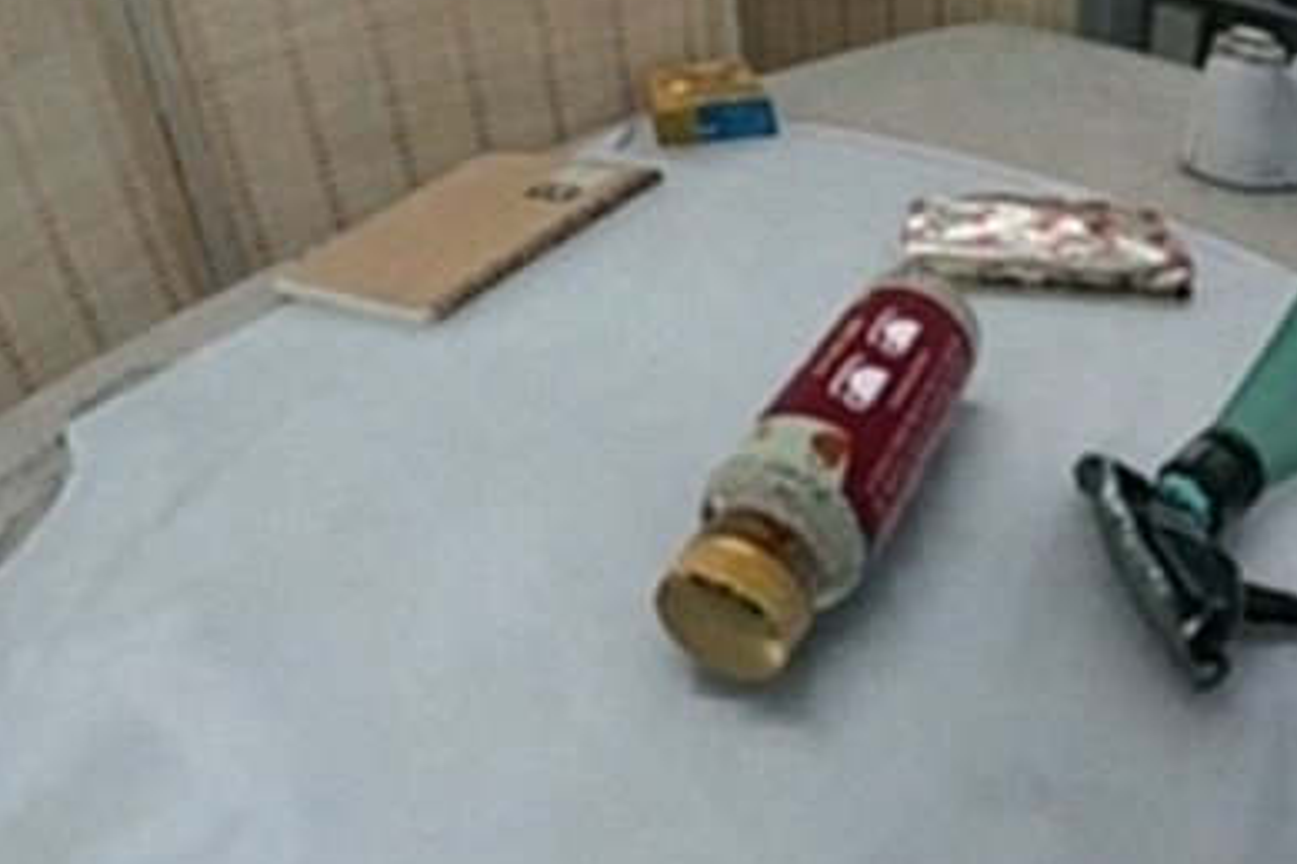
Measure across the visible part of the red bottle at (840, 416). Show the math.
True size ≈ 5.1 cm
Edge pixels: (787, 381), (920, 471)
Size in pixels = √((920 - 787)² + (471 - 381)²) = 161 px
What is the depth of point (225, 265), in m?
0.638
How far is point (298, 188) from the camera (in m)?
0.637
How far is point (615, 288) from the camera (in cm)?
45.1
